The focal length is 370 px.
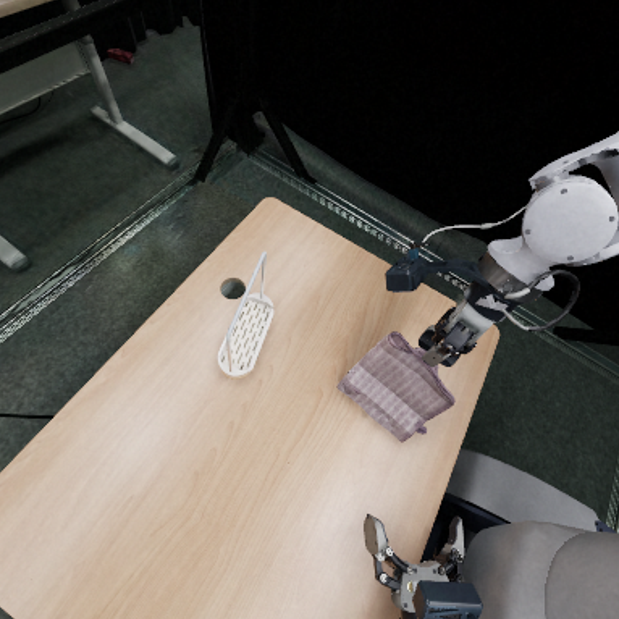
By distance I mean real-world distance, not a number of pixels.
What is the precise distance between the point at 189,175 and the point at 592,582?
67.67 inches

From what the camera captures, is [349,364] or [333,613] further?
[349,364]

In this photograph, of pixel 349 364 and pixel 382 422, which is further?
pixel 349 364

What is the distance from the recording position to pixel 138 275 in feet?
4.67

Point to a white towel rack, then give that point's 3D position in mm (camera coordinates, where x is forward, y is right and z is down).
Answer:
[244,325], at (692, -119, 28)

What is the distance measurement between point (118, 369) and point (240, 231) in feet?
1.18

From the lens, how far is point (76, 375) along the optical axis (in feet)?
4.04

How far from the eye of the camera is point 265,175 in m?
1.76

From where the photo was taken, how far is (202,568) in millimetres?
537

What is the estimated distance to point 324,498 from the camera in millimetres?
597

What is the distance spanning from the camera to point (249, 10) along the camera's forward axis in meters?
1.48

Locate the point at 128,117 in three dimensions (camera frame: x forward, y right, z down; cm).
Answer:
(179.3, -88.2, -94.4)

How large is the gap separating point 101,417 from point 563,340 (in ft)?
5.43

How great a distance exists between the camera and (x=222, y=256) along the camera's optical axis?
0.77 metres

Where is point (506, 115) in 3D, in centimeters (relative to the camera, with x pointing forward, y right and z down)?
(133.9, 72.6, -71.6)

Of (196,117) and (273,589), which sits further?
(196,117)

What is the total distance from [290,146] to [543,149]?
1.01 meters

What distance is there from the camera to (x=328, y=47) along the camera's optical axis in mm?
1528
